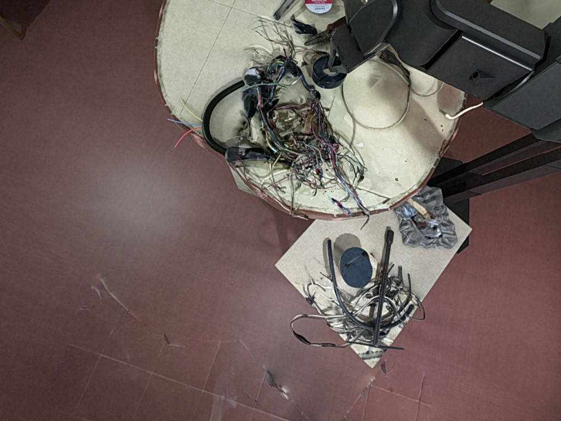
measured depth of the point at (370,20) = 32.7 centimeters
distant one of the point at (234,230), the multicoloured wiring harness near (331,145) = The point at (234,230)
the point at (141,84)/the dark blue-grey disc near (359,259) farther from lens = The point at (141,84)
